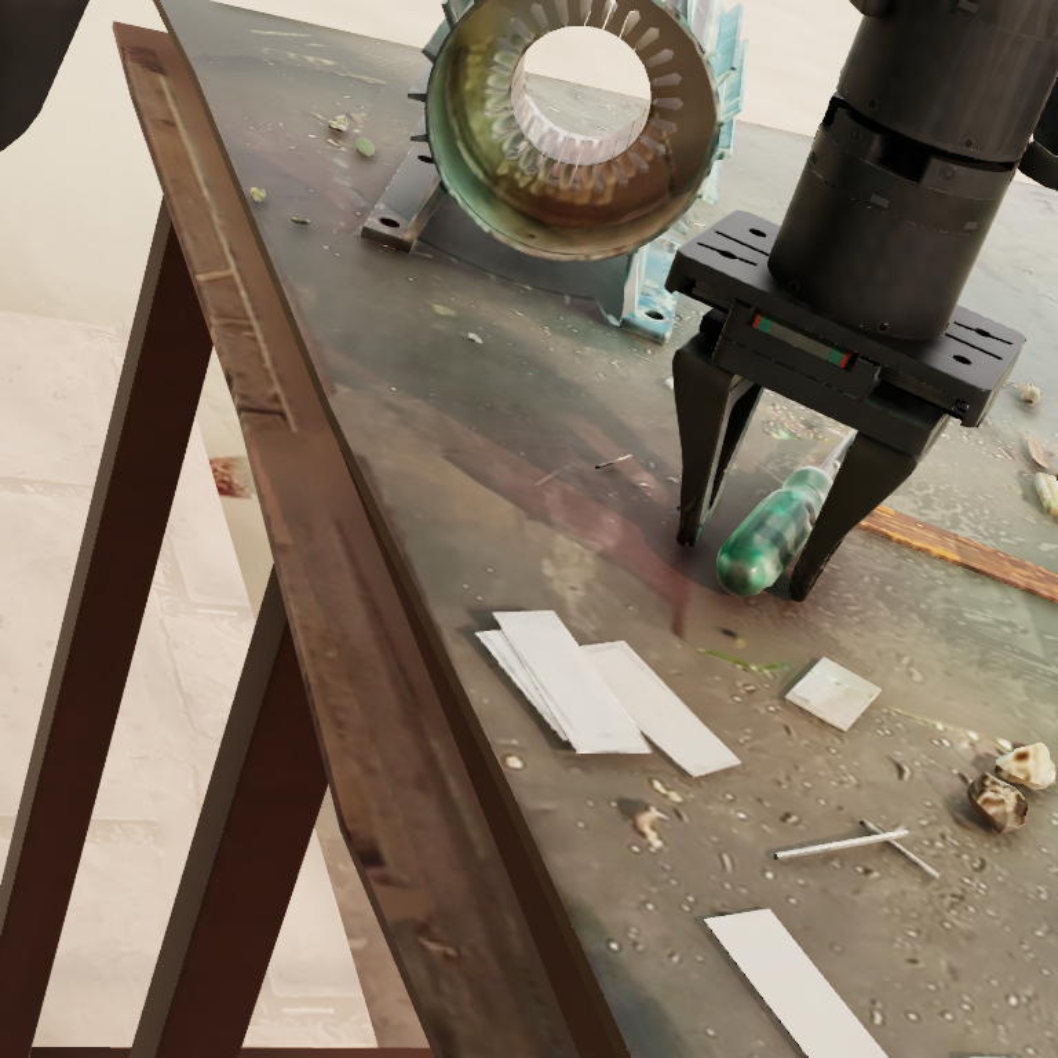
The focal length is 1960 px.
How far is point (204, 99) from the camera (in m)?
0.86
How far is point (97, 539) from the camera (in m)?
1.05
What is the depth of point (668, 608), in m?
0.60
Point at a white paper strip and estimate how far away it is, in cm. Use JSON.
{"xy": [806, 1024], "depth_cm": 45.2}
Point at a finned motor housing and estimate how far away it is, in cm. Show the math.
Pixel: (683, 106)
Opposite edges: (417, 78), (720, 178)
Size in the image = sqrt((720 - 417)**2 + (178 - 78)**2) = 319 px
Real size ~ 12.5 cm
Distance from the camera = focal length * real size / size in the image = 1960 * 12.5 / 319 = 76.8 cm
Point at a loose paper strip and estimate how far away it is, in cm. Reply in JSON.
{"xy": [568, 703], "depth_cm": 53.1}
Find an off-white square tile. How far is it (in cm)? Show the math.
Pixel: (849, 692)
Opposite edges: (803, 677), (863, 711)
Size in the image = sqrt((863 - 803)**2 + (711 - 677)**2) = 69 px
Real size ~ 2.0 cm
Distance from the camera = focal length * real size / size in the image = 1960 * 2.0 / 69 = 56.8 cm
